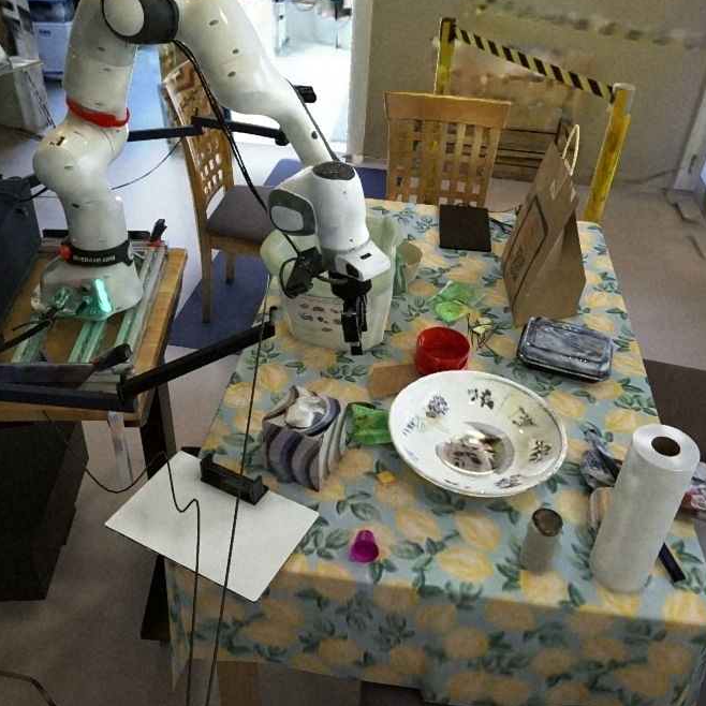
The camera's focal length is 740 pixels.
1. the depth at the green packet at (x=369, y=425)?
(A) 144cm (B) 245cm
A
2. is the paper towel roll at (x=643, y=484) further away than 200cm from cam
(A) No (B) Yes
A
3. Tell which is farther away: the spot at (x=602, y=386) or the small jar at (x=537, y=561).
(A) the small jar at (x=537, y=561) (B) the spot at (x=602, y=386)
B
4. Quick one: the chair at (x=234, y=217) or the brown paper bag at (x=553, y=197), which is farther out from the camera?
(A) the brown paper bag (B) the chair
B
